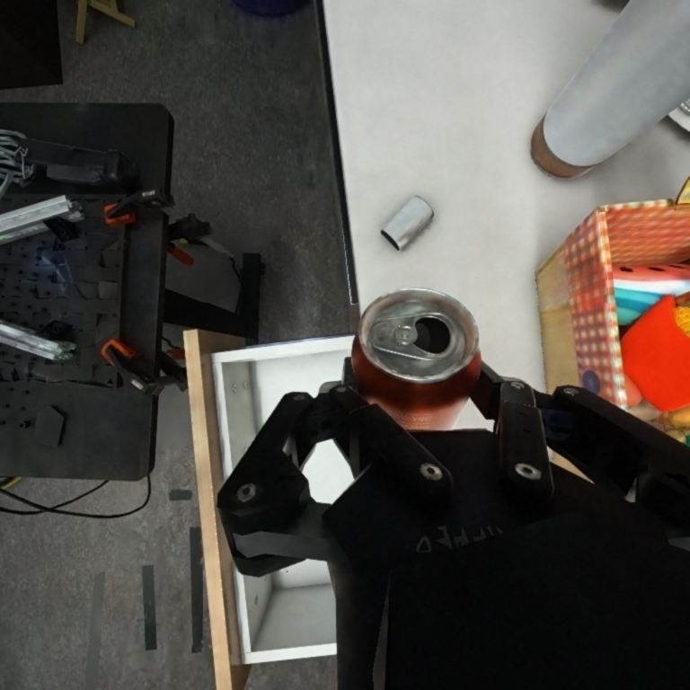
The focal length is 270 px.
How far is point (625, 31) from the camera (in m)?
0.185
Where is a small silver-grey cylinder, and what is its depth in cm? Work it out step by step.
Position in the image: (392, 230)
Edge pixels: (398, 212), (417, 232)
Span in the image = √((417 − 398)² + (232 − 212)²) = 28 px
True span ≈ 2.9 cm
Depth = focal length × true span ÷ span in the image = 270 × 2.9 ÷ 28 = 28.0 cm
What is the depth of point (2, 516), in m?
1.159
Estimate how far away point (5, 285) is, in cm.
42.1
